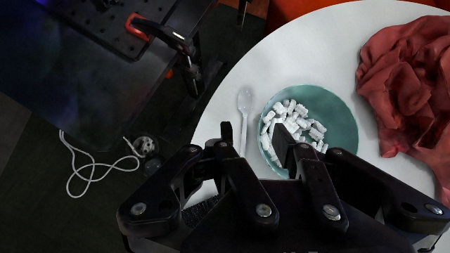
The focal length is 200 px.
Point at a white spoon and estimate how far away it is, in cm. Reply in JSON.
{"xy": [247, 98], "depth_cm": 39.5}
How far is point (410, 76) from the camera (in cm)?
34.6
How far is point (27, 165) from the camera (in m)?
1.046
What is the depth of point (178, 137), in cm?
111.7
